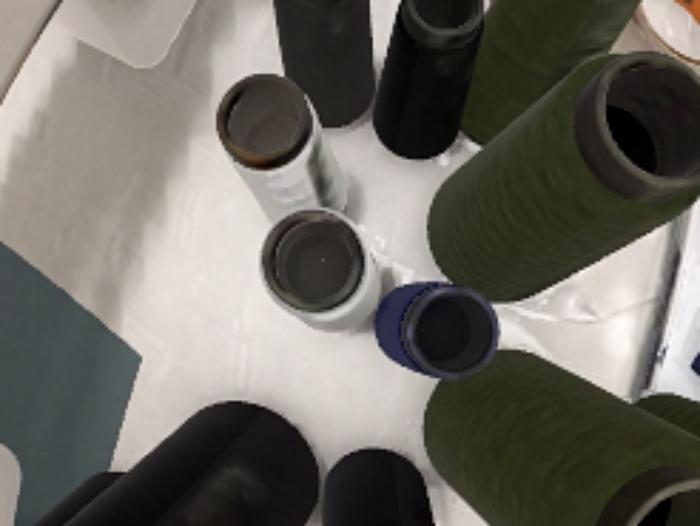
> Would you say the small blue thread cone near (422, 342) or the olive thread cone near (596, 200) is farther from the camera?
small blue thread cone
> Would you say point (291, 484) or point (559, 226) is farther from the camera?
point (291, 484)
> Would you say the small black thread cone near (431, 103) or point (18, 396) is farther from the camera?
point (18, 396)
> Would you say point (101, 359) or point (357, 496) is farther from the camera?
point (101, 359)
